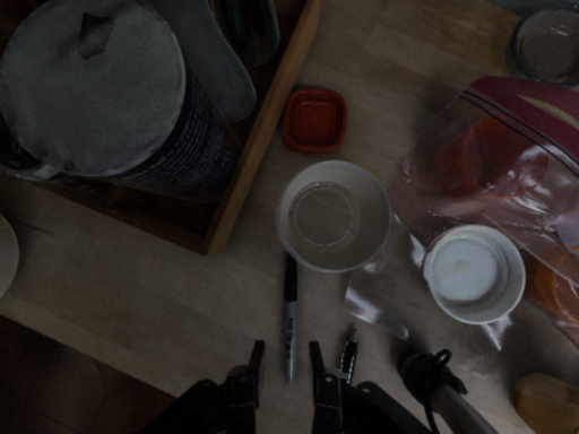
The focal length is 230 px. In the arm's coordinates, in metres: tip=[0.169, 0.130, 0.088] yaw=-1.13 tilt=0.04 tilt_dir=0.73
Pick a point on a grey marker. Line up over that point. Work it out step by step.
Grey marker: at (292, 339)
Spot straight below the gripper: (288, 316)
Error right in the image ≈ 0.004 m
Error up in the image ≈ -0.023 m
Image right, in the arm's axes = (cos(yaw), sin(yaw)) = (cos(-1.13), sin(-1.13)) = (0.427, -0.904)
Image up, in the arm's axes = (-sin(yaw), cos(yaw)) = (0.904, 0.427)
Move = error right × image right + error up × image up = 0.004 × (0.427, -0.904) + (-0.023) × (0.904, 0.427) = (-0.019, -0.013) m
Target = tip + move = (0.169, 0.130) + (-0.019, -0.013) = (0.150, 0.117) m
Length of the move = √((-0.019)² + (-0.013)²) = 0.023 m
Lined up before the move (within 0.02 m)? 0.023 ≥ 0.02, so no
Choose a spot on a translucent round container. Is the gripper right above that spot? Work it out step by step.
Translucent round container: at (316, 220)
Spot straight below the gripper: (288, 316)
Error right in the image ≈ 0.030 m
Error up in the image ≈ 0.098 m
Image right, in the arm's axes = (cos(yaw), sin(yaw)) = (cos(-1.13), sin(-1.13)) = (0.427, -0.904)
Image up, in the arm's axes = (-sin(yaw), cos(yaw)) = (0.904, 0.427)
Move = error right × image right + error up × image up = 0.030 × (0.427, -0.904) + 0.098 × (0.904, 0.427) = (0.101, 0.015) m
Target = tip + move = (0.169, 0.130) + (0.101, 0.015) = (0.270, 0.145) m
Length of the move = √(0.101² + 0.015²) = 0.102 m
Lined up (within 0.02 m)? 0.102 ≥ 0.02, so no
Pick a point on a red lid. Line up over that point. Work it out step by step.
Red lid: at (318, 122)
Spot straight below the gripper: (288, 316)
Error right in the image ≈ 0.032 m
Error up in the image ≈ 0.203 m
Image right, in the arm's axes = (cos(yaw), sin(yaw)) = (cos(-1.13), sin(-1.13)) = (0.427, -0.904)
Image up, in the arm's axes = (-sin(yaw), cos(yaw)) = (0.904, 0.427)
Move = error right × image right + error up × image up = 0.032 × (0.427, -0.904) + 0.203 × (0.904, 0.427) = (0.197, 0.058) m
Target = tip + move = (0.169, 0.130) + (0.197, 0.058) = (0.366, 0.188) m
Length of the move = √(0.197² + 0.058²) = 0.205 m
Lined up before the move (within 0.02 m)? 0.205 ≥ 0.02, so no
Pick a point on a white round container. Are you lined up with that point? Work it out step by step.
White round container: at (477, 259)
Spot straight below the gripper: (288, 316)
Error right in the image ≈ 0.197 m
Error up in the image ≈ 0.057 m
Image right, in the arm's axes = (cos(yaw), sin(yaw)) = (cos(-1.13), sin(-1.13)) = (0.427, -0.904)
Image up, in the arm's axes = (-sin(yaw), cos(yaw)) = (0.904, 0.427)
Move = error right × image right + error up × image up = 0.197 × (0.427, -0.904) + 0.057 × (0.904, 0.427) = (0.136, -0.154) m
Target = tip + move = (0.169, 0.130) + (0.136, -0.154) = (0.305, -0.024) m
Length of the move = √(0.136² + (-0.154)²) = 0.205 m
Lined up (within 0.02 m)? 0.205 ≥ 0.02, so no
